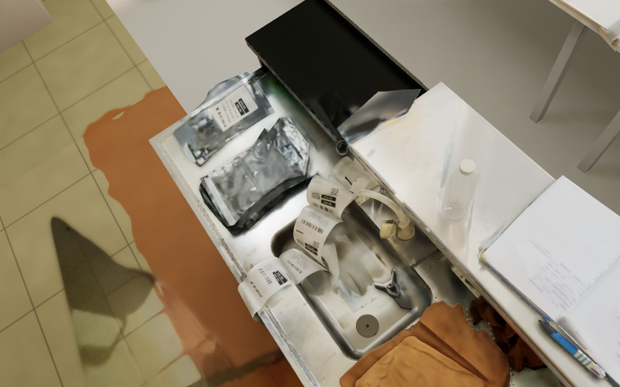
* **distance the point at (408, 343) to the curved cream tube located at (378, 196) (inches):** 14.5
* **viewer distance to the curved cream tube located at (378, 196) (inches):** 45.8
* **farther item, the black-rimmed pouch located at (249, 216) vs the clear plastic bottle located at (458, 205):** black-rimmed pouch
